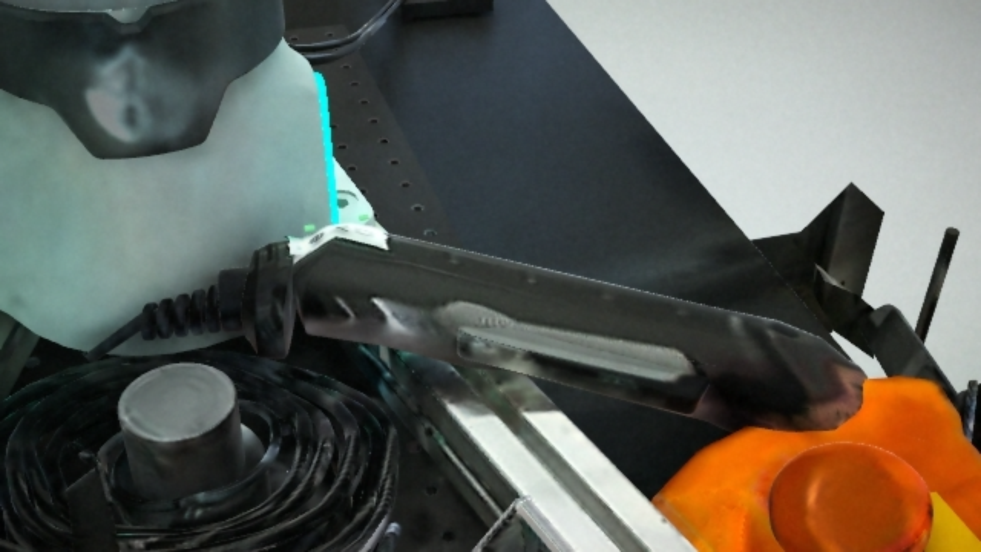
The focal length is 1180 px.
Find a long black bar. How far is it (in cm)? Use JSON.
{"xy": [779, 388], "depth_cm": 48.0}
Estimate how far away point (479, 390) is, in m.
0.49
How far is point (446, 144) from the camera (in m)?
0.73
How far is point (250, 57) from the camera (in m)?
0.44
